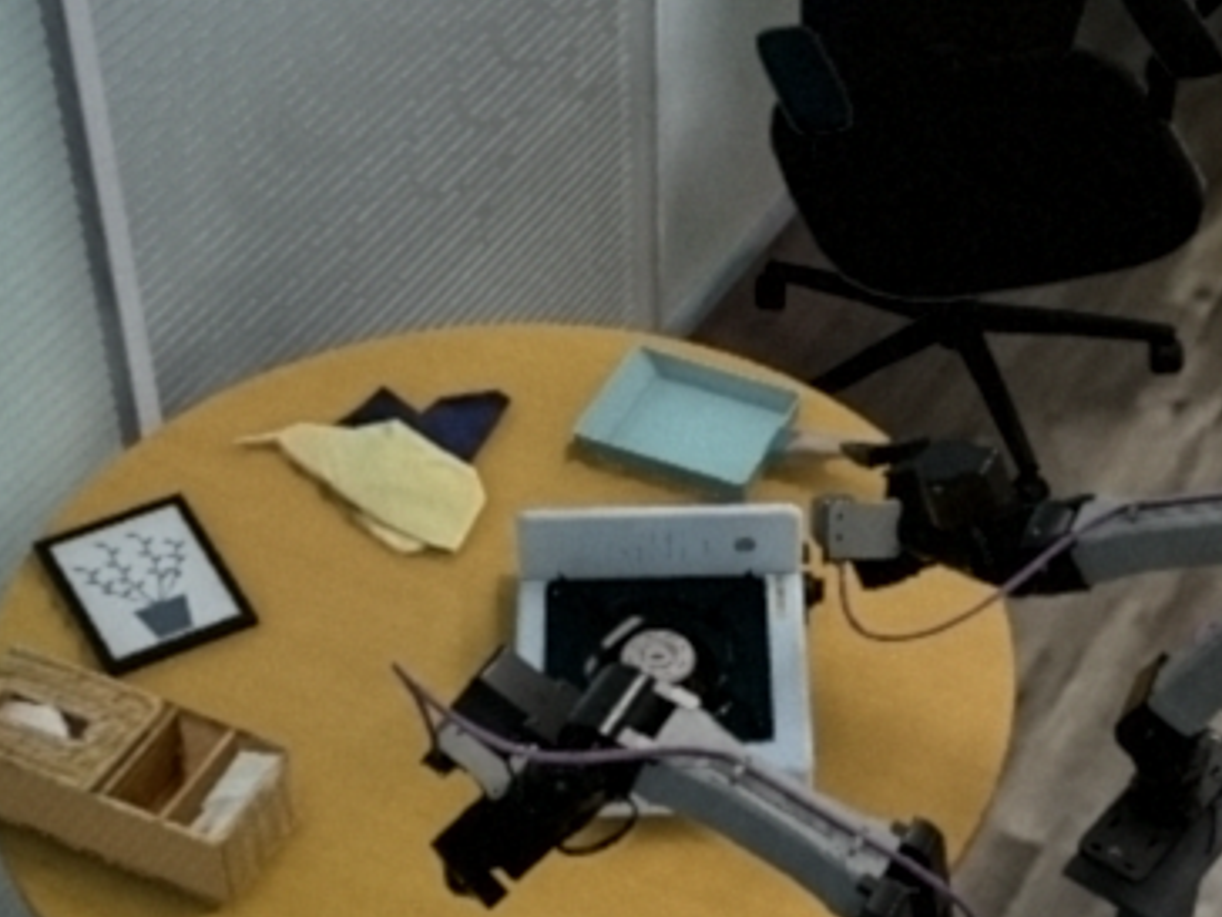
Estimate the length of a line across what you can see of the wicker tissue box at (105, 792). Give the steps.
Real span ~ 15.1 cm
Edges: (84, 849), (145, 692)
Apparent span = sqrt((145 - 84)**2 + (849 - 692)**2) = 168 px
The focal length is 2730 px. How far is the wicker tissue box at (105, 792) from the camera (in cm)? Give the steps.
Depth = focal length * real span / apparent span = 2730 * 15.1 / 168 = 245.4 cm
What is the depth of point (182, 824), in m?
2.44
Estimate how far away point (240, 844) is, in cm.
241.8
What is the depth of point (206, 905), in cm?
244.1
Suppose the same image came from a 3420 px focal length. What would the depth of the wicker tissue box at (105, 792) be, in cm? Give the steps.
Depth = focal length * real span / apparent span = 3420 * 15.1 / 168 = 307.4 cm
